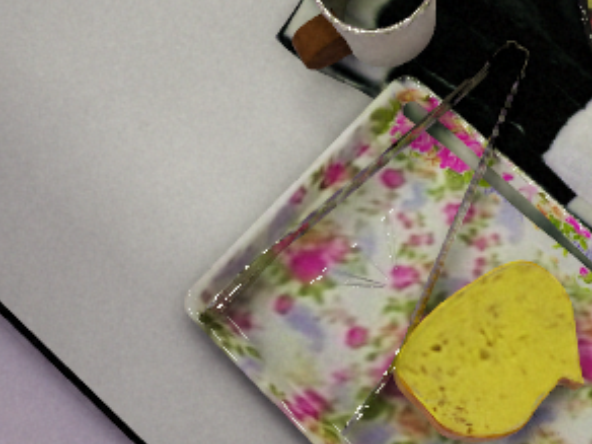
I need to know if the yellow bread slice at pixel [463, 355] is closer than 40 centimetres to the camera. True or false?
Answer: false
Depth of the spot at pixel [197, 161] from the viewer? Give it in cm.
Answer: roughly 73.4 centimetres
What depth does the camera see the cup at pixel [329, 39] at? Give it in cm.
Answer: roughly 67.2 centimetres
